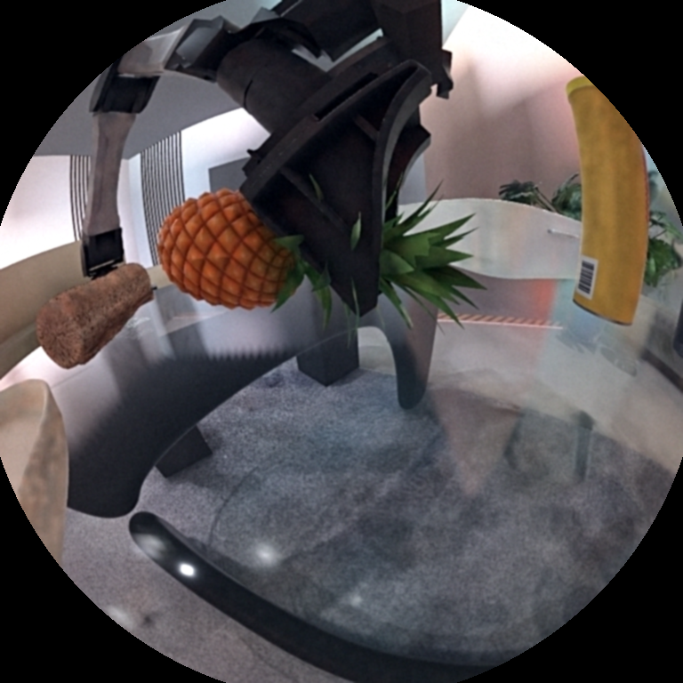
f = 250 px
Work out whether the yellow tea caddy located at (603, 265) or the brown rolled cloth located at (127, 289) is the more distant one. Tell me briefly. The brown rolled cloth sits farther back.
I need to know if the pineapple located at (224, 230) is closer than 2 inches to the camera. Nope.
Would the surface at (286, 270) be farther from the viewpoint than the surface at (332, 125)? Yep.
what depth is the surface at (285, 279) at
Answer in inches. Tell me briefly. Maybe 5.5 inches.
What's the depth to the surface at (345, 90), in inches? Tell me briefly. It's roughly 2.8 inches from the lens.
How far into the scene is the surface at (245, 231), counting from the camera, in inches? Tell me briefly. It's roughly 4.5 inches from the lens.
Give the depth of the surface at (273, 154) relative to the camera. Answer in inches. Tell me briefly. I'd say 3.2 inches.
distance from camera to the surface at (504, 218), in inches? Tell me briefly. I'd say 7.0 inches.
